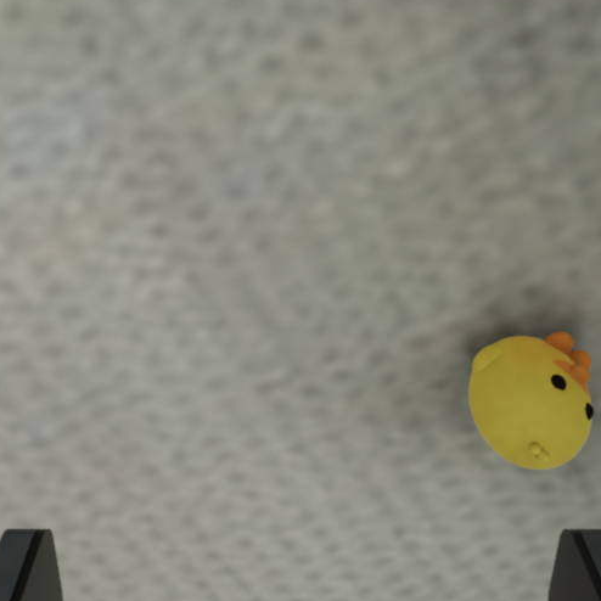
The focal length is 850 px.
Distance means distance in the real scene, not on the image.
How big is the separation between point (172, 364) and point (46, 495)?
0.212ft

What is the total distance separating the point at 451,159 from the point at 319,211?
0.119ft

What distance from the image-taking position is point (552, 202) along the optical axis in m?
0.223

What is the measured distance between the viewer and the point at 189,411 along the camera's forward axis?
0.252 meters

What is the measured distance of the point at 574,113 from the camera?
212 mm

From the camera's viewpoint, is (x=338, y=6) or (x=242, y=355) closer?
(x=338, y=6)

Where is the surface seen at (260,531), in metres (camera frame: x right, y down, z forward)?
(-0.013, 0.074, 0.274)

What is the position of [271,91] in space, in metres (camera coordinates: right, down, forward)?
(-0.007, -0.051, 0.208)

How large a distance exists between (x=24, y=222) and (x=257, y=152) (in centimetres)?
6.5

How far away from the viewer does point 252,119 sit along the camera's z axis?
0.211 metres

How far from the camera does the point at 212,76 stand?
20.6cm

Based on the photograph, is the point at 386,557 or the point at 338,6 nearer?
the point at 338,6

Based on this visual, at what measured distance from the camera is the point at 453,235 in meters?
0.226

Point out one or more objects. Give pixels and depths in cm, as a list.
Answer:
- yellow duck [523, 381]: 21.4 cm

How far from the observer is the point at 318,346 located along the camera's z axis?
0.793ft

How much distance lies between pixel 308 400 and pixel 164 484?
0.179ft

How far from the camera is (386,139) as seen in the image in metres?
0.214

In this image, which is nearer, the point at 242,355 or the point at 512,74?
the point at 512,74
